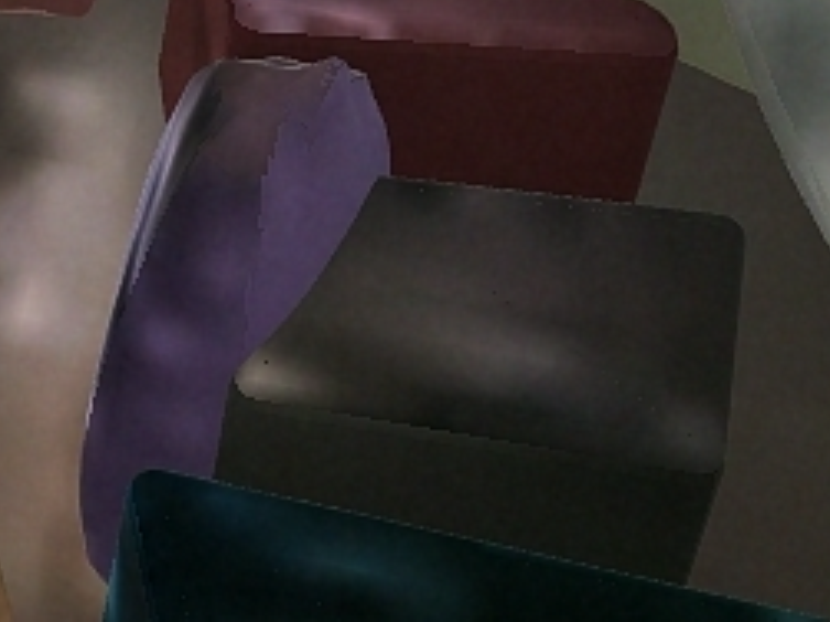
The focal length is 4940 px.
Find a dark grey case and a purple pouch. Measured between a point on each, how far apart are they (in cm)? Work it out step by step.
Dark grey case: pixel (457, 342), depth ~ 51.2 cm
Purple pouch: pixel (252, 190), depth ~ 49.7 cm
Difference in the image plane ~ 2.7 cm
Depth difference = 51.2 - 49.7 = 1.5 cm
Total distance = sqrt(difference in the image plane**2 + depth difference**2) = sqrt(2.7**2 + 1.5**2) = 3.1 cm
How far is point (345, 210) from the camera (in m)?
0.517
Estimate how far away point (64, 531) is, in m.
0.565
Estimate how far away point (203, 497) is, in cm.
51.4
